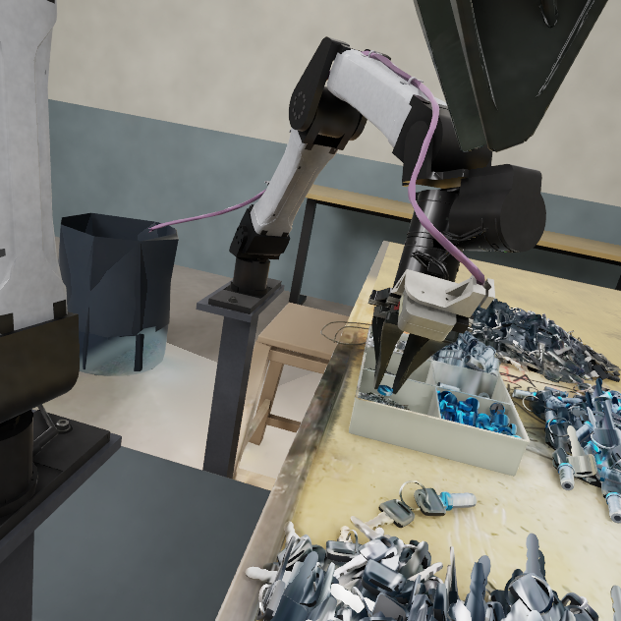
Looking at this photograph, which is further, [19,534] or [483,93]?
[19,534]

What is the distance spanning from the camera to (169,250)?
2.289 metres

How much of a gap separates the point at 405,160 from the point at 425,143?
7.8cm

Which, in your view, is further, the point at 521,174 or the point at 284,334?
the point at 284,334

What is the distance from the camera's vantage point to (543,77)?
15.3 cm

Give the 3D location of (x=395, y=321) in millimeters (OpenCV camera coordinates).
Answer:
(76, 10, 468)

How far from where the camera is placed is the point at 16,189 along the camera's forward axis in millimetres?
283

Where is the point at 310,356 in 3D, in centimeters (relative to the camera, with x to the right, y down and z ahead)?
(0.1, 13.3, 151.4)

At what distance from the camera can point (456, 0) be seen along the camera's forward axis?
14.5cm

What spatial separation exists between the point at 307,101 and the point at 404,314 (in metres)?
0.383

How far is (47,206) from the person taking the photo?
12.08 inches

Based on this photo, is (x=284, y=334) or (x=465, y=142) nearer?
(x=465, y=142)

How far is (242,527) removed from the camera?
0.796 metres

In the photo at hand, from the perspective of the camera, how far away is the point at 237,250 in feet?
2.925

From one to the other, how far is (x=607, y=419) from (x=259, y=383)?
3.503ft

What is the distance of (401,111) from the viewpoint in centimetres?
52.4

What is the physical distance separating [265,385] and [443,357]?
1297mm
